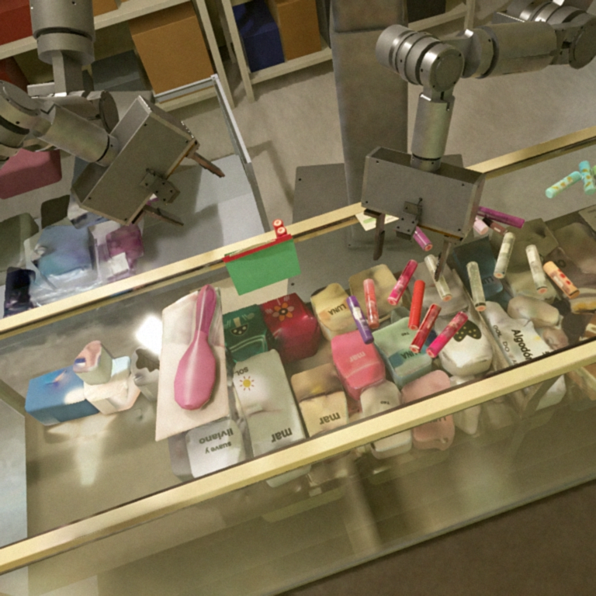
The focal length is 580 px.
Which of the hairbrush at (x=179, y=386) and the surface at (x=431, y=37) is the camera farther from? Use a full sentence.
Comparing the hairbrush at (x=179, y=386) with the surface at (x=431, y=37), the object at greater depth is the hairbrush at (x=179, y=386).
Which of the surface at (x=342, y=72) and the pink lip gloss tube at (x=447, y=334) is the camera farther from? Use a full sentence.
Comparing the surface at (x=342, y=72) with the pink lip gloss tube at (x=447, y=334), the object at greater depth is the surface at (x=342, y=72).
Which of the purple gloss tube at (x=365, y=328) and the surface at (x=71, y=208) is the camera farther from? Use a full sentence.
Comparing the purple gloss tube at (x=365, y=328) with the surface at (x=71, y=208), the object at greater depth is the surface at (x=71, y=208).
Which of the surface at (x=390, y=128) and the surface at (x=94, y=170) is the camera farther from? Use a full sentence.
Comparing the surface at (x=390, y=128) with the surface at (x=94, y=170), the object at greater depth is the surface at (x=390, y=128).
